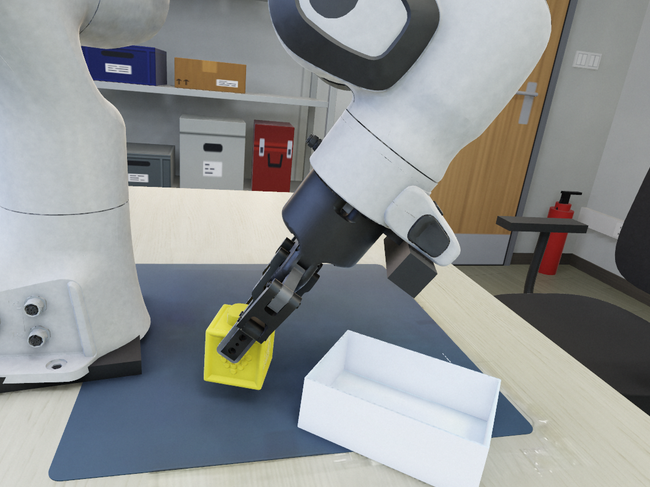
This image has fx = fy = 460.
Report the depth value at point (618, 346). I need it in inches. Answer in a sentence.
Measured from the camera, point (618, 346) is 44.8 inches away.
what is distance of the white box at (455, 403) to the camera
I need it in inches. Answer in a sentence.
The white box at (455, 403) has a depth from the camera of 16.7 inches.
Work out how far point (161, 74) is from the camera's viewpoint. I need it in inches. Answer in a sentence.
In this image, the depth of point (161, 74) is roughly 74.6 inches.
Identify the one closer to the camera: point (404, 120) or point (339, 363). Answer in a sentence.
Of point (339, 363) and point (404, 120), the one nearer the lens is point (404, 120).
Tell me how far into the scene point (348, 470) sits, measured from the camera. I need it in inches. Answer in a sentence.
The camera is separated from point (348, 470) by 13.8 inches.
